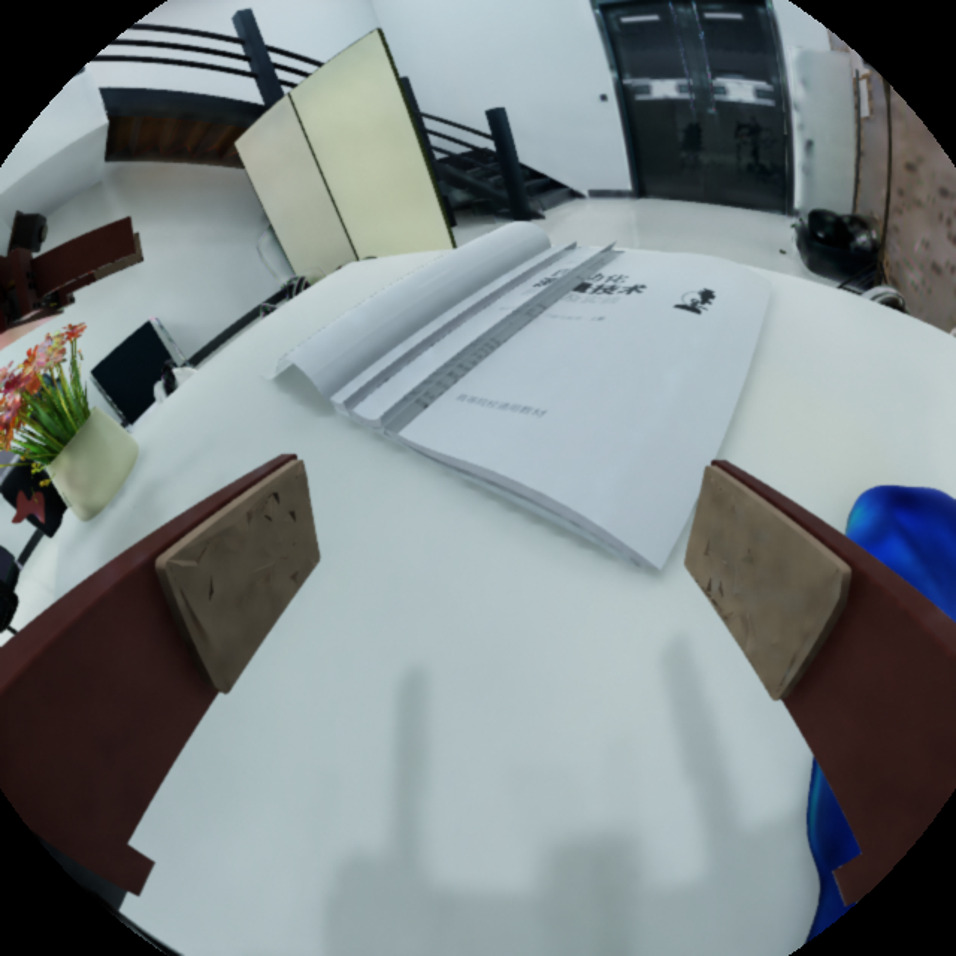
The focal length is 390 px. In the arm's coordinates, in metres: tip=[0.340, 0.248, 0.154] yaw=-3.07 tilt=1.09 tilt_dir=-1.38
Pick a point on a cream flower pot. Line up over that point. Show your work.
Cream flower pot: at (73, 454)
Where the gripper would land: (543, 628)
Error right in the image ~ -0.407 m
Error up in the image ~ 0.113 m
Image right, in the arm's axes = (cos(yaw), sin(yaw)) = (cos(-3.07), sin(-3.07)) = (-0.997, -0.072)
Image up, in the arm's axes = (-sin(yaw), cos(yaw)) = (0.072, -0.997)
Move = error right * image right + error up * image up = -0.407 * (-0.997, -0.072) + 0.113 * (0.072, -0.997) = (0.414, -0.083) m
Target = tip + move = (0.340, 0.248) + (0.414, -0.083) = (0.754, 0.165) m
Distance to move = sqrt(0.414**2 + (-0.083)**2) = 0.422 m
Lined up to begin with (within 0.02 m)? 0.422 >= 0.02, so no
